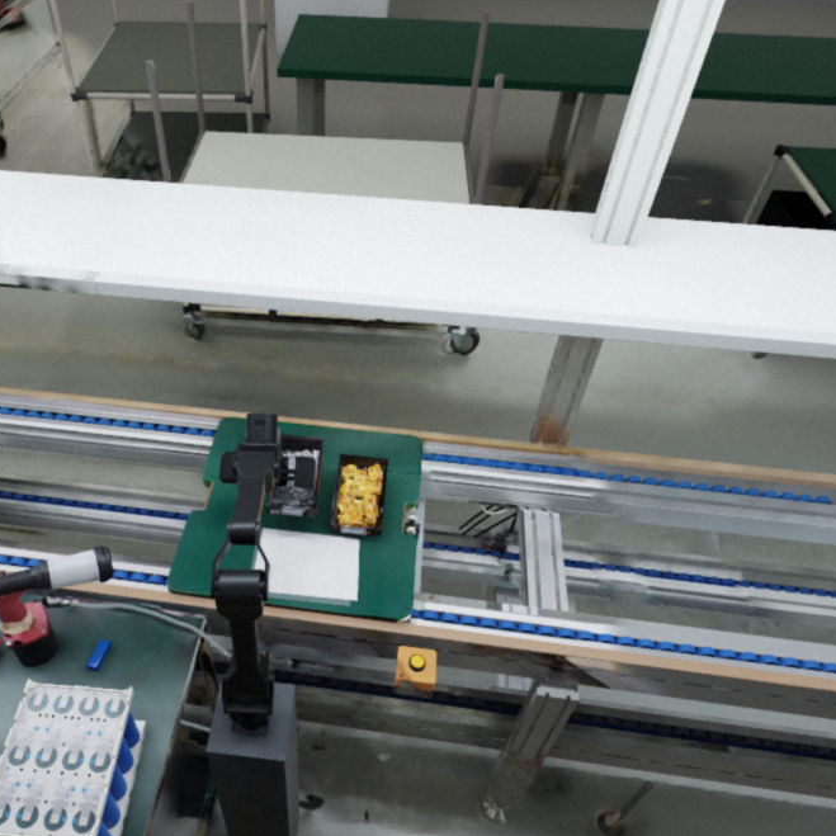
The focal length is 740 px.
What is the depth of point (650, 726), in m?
1.663
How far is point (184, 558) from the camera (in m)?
1.520
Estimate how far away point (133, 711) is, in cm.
134.4
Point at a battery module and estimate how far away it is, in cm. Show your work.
Pixel: (52, 740)
Endpoints: (0, 758), (131, 790)
Apparent size = √((131 − 0)² + (790 − 758)²) = 135 px
Actual size ≈ 22.1 cm
Depth = focal length × actual size / apparent size = 740 × 22.1 / 135 = 121.1 cm
